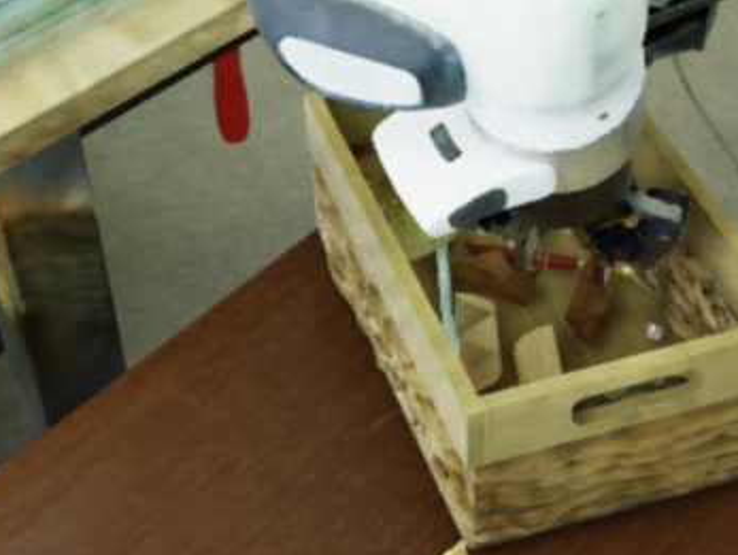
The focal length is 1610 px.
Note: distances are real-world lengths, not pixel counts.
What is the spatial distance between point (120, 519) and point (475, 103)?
344 mm

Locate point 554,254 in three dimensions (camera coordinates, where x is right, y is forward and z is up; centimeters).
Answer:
(12.0, 105.6, 1.5)

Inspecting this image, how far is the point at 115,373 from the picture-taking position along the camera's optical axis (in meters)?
1.17

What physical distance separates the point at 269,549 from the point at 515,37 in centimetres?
36.7

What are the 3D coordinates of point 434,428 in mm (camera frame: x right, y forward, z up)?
(36, 893, -84)

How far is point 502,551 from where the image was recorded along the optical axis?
2.974ft

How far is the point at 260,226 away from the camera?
1.98 meters

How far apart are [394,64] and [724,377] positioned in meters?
0.28

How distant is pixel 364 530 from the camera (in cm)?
92.0

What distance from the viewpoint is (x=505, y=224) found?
3.086ft

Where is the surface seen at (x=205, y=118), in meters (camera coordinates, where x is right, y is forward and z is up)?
(-0.219, 2.143, 0.213)

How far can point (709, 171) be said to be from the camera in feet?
6.66

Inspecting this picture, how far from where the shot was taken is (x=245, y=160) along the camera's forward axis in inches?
81.69

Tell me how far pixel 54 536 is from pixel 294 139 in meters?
1.23

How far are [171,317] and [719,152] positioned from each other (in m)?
0.72

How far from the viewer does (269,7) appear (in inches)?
28.30

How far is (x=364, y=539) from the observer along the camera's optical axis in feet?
3.00

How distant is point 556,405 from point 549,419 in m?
0.01

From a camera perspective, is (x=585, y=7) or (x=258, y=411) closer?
(x=585, y=7)
